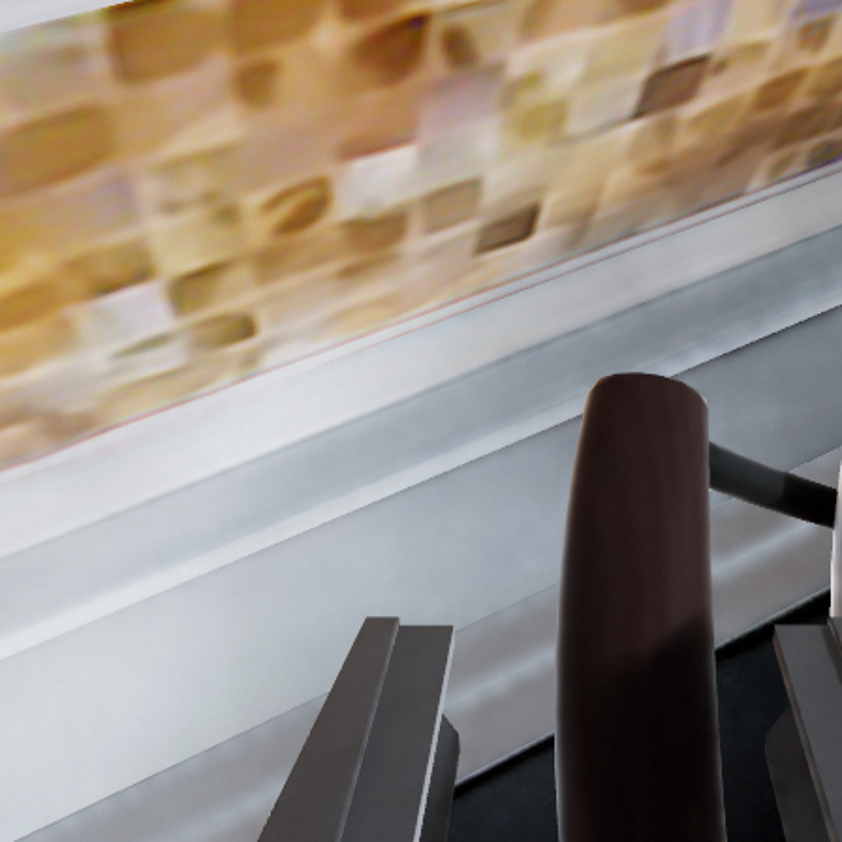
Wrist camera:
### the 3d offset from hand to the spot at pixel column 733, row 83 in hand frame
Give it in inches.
right: 1.4 inches, up: 2.6 inches, forward: 7.0 inches

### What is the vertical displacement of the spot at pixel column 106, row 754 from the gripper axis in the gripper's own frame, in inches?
down: 4.5 inches

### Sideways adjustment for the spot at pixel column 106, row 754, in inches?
left: 5.5 inches

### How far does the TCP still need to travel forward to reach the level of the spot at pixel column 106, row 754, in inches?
about 5.3 inches

